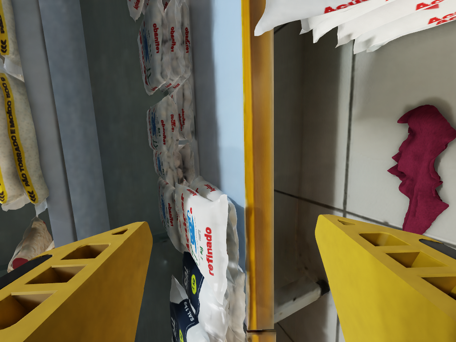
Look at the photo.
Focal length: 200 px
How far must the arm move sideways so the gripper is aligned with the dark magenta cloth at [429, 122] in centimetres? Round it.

right by 27

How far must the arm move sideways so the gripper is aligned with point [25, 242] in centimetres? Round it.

left by 30

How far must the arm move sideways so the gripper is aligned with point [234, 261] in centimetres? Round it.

right by 1

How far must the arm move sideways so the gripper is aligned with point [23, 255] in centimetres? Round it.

left by 28

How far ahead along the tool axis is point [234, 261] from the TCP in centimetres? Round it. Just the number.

14

